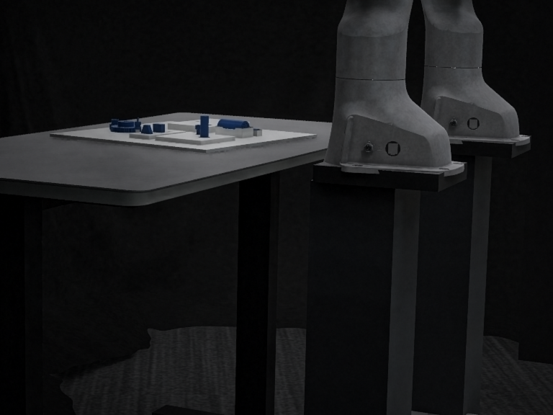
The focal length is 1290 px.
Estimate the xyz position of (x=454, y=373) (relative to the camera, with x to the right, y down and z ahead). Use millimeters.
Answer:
(348, 324, 2521)

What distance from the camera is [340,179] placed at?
2.006m

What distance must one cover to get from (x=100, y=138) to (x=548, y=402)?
152.8 centimetres

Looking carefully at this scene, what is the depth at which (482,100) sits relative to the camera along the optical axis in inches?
96.35

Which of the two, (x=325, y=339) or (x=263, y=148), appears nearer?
(x=325, y=339)

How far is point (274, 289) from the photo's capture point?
9.845 feet

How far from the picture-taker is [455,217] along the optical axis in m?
2.477

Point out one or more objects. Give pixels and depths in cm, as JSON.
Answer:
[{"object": "white task board", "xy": [181, 135], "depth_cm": 250.0}, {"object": "large blue cylinder", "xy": [227, 125], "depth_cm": 256.6}]

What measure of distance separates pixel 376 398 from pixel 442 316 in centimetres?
50.1

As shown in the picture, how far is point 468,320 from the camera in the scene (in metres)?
2.504

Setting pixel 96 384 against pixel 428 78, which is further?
pixel 96 384

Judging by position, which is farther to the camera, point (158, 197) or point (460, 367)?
point (460, 367)

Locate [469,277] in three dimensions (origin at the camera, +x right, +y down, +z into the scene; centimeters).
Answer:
(37.0, 13.3, 248.3)

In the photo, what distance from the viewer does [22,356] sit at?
211.5 centimetres

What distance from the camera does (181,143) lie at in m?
2.435

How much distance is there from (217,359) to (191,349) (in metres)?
0.137

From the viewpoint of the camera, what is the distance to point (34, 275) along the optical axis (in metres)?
2.115

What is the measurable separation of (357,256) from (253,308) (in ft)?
3.250
